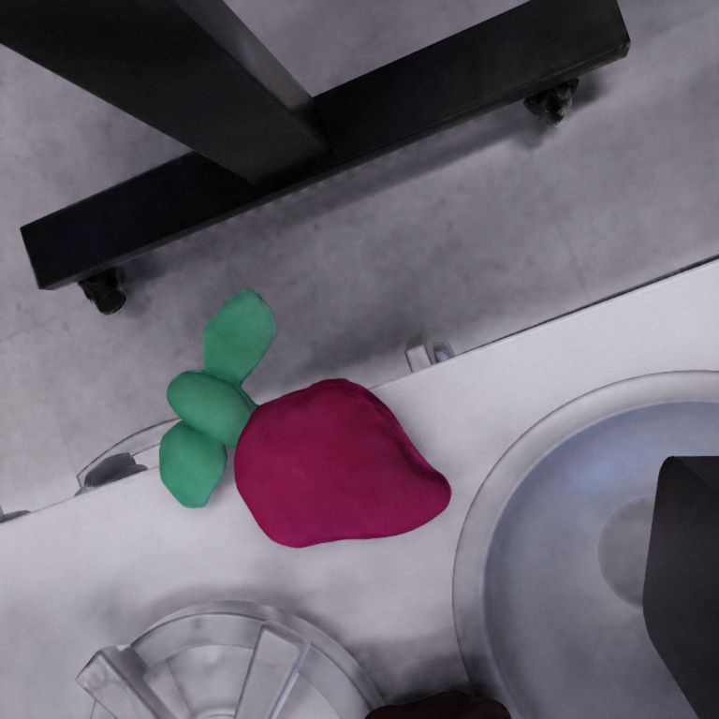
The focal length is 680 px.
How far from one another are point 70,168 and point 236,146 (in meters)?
0.341

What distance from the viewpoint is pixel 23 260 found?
2.633 ft

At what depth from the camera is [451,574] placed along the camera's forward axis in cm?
25.4

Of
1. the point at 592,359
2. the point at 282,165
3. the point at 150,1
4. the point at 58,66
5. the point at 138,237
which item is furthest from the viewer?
the point at 138,237

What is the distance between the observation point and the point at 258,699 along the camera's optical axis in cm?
24.6

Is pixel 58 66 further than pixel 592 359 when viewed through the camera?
Yes

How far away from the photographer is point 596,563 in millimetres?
300

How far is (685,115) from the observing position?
2.042 ft

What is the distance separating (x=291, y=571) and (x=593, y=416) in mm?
129

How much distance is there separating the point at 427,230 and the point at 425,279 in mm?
48

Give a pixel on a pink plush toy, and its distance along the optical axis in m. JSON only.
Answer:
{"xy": [342, 441], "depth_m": 0.225}

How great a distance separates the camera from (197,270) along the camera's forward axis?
748 mm

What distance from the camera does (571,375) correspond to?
0.790 ft

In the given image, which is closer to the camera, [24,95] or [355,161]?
[355,161]

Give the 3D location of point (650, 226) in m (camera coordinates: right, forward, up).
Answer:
(0.269, 0.633, 0.123)

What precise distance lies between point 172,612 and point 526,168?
1.741ft

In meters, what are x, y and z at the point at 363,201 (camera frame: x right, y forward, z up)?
(0.004, 0.699, 0.161)

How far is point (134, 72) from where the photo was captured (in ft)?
1.284
